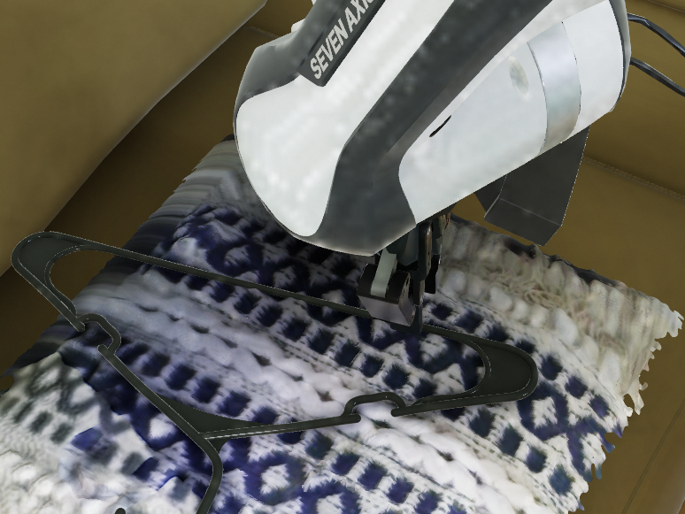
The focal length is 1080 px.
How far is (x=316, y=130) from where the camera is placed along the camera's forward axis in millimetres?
409

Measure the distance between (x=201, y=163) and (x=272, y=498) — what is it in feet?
1.168

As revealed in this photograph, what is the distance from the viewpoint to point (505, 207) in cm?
56.3

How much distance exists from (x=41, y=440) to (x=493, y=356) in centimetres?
31.9

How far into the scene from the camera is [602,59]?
46.0 centimetres

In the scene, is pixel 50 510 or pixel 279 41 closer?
pixel 279 41

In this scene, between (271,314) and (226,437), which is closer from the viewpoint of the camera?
(226,437)

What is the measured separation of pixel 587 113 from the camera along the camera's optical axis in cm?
47.5

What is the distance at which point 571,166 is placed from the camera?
586mm

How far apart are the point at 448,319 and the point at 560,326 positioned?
84 millimetres

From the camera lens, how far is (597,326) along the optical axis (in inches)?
31.49

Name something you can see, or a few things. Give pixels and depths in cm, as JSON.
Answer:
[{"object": "dark clothes hanger", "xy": [27, 257], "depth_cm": 84.7}]

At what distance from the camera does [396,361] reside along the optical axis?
0.770 metres

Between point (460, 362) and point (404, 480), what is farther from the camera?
point (460, 362)

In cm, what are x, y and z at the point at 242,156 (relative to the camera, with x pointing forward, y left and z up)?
(46.5, 4.3, 4.3)

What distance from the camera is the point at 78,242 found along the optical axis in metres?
0.853

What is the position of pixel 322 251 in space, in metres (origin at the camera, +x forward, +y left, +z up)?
(0.845, 0.016, 0.004)

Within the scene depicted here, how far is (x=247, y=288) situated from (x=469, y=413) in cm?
19.5
